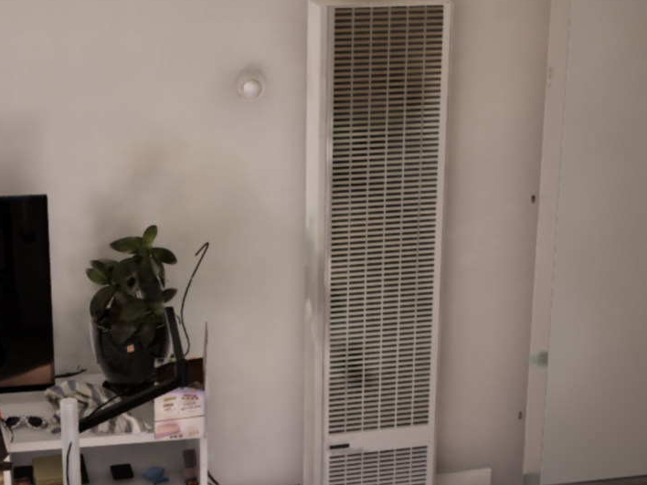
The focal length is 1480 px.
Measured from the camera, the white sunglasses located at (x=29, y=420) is 4.09 metres away.
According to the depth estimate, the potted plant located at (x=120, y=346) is 4.17 metres from the camera.
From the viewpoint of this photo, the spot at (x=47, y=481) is 4.16 metres away.
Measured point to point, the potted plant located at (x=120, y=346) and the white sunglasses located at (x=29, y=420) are 0.32 metres apart.
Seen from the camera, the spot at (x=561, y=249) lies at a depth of 4.79 metres.
